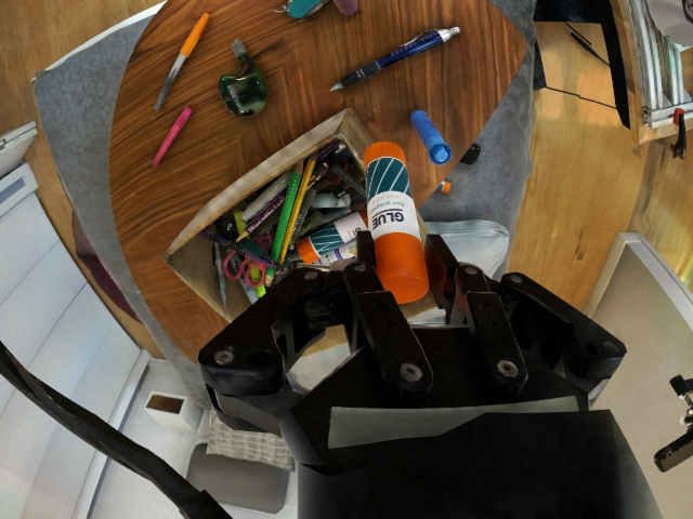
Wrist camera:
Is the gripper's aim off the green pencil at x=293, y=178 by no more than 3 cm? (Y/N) N
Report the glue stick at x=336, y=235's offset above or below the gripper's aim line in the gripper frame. The TCP, moving up or down in the gripper's frame to center on the glue stick at x=336, y=235, needs to go 6.7 cm down.
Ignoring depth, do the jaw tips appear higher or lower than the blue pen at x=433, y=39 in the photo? The jaw tips are lower in the photo.
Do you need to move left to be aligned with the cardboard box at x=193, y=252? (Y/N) Y
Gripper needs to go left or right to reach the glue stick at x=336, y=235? That's left.
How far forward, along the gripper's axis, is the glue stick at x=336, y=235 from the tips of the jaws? Approx. 17.3 cm.
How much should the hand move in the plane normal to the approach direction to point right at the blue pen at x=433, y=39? The gripper should go 5.7 cm to the right and 13.7 cm up.
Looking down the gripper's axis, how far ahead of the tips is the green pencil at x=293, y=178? Around 14.5 cm forward.
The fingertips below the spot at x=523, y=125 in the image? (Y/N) Y.
